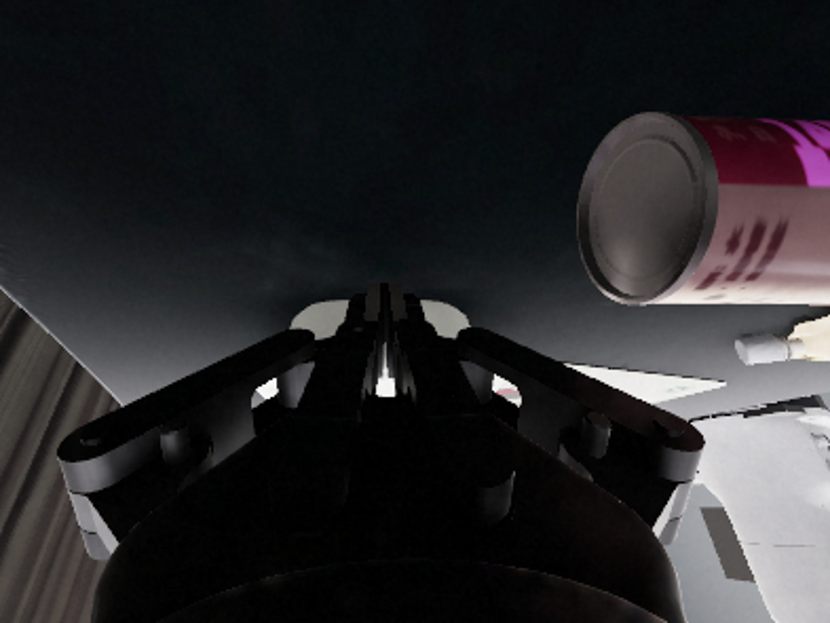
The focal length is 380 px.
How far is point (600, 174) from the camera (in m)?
0.123
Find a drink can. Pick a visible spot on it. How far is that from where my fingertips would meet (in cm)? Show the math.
Where the fingertips would meet: pixel (384, 312), depth: about 15.5 cm
Drink can: pixel (799, 193), depth: about 8.2 cm
Ahead = object depth - fingertip depth = 8.2 - 15.5 = -7.3 cm
Right of the fingertips: about 9.0 cm
Down from the fingertips: about -3.6 cm
Distance = sqrt(ahead^2 + right^2 + down^2) = sqrt((-7.3)^2 + 9.0^2 + (-3.6)^2) = 12.1 cm
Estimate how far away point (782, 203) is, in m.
0.082
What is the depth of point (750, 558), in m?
0.476
